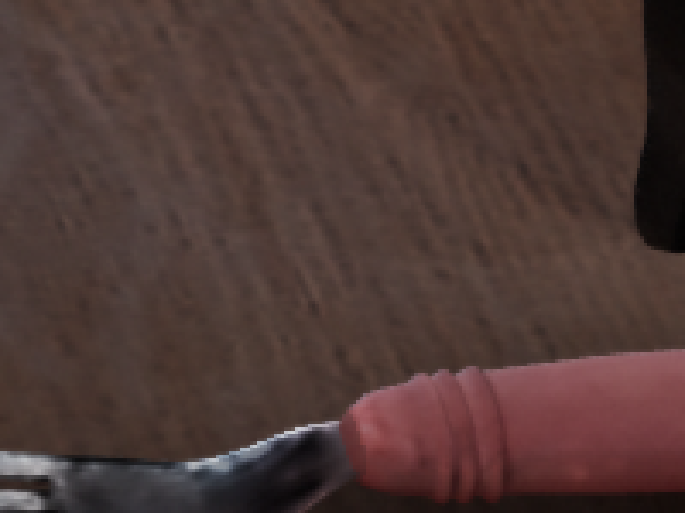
sensor-to-fork at [642, 398] distance (millimeters): 652
sensor-to-pixel [676, 25] distance (millimeters): 563
sensor-to-pixel [344, 159] distance (millimeters): 713
sensor-to-pixel [611, 449] distance (millimeters): 647
